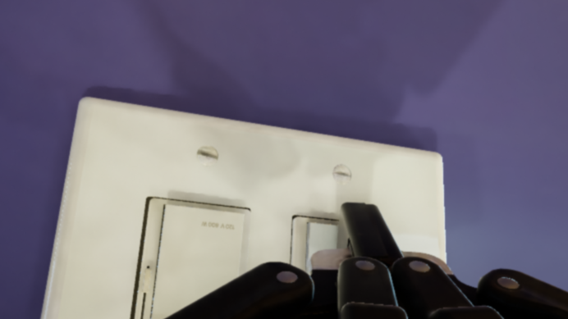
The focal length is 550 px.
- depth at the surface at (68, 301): 14.9cm
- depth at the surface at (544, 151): 22.8cm
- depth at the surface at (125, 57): 17.8cm
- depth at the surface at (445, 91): 21.9cm
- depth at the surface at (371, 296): 11.2cm
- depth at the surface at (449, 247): 20.0cm
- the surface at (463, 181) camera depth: 21.0cm
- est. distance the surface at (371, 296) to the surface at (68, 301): 8.5cm
